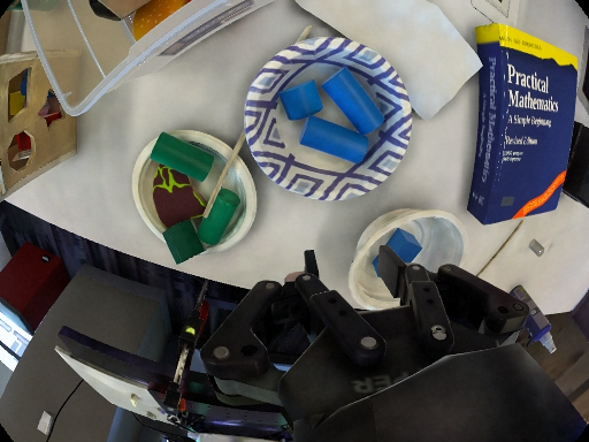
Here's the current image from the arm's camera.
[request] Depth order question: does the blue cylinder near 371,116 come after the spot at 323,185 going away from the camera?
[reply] no
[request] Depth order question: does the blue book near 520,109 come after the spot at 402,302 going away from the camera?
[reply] yes
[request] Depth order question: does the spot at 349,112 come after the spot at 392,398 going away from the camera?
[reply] yes
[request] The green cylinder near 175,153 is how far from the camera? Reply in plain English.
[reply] That's 20 cm.
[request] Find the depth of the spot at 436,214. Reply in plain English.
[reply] Its depth is about 22 cm.
